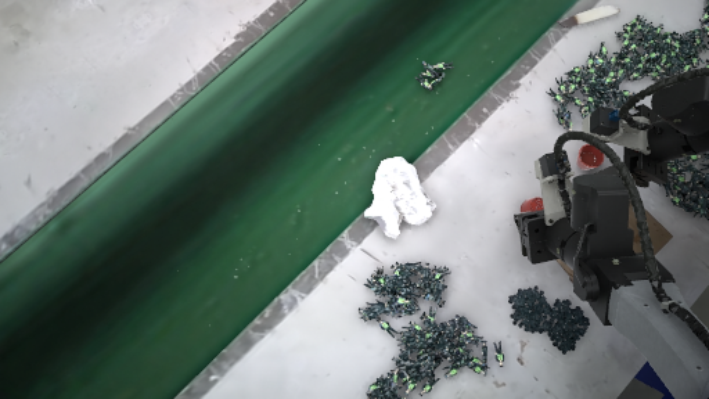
Please compare the white cloth rag at pixel (x=393, y=201) and the spot at (x=658, y=366) and say which is nearer to the camera. The spot at (x=658, y=366).
Depth reading at the spot at (x=306, y=197)? (in centimeters) No need to be exact. Don't use digits. Ninety-five centimetres.
Quick one: the craft knife at pixel (x=591, y=13) or the spot at (x=133, y=341), which is farther out from the camera? The craft knife at pixel (x=591, y=13).
Camera distance of the spot at (x=388, y=186)? (in centimeters) No need to be exact. Don't use digits. Ninety-two centimetres.
